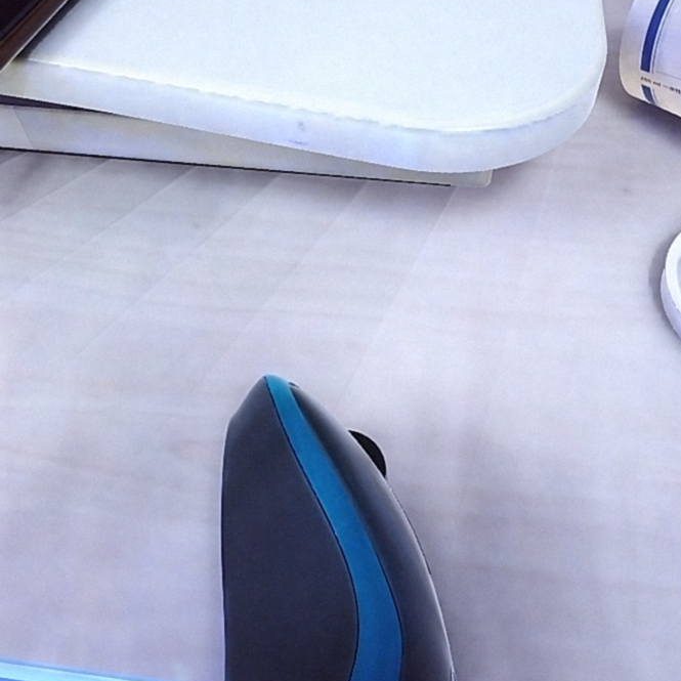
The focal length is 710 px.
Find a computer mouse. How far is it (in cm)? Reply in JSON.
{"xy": [322, 494], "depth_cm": 12.7}
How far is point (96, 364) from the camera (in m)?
0.210
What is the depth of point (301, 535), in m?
0.126
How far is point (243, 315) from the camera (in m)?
0.221
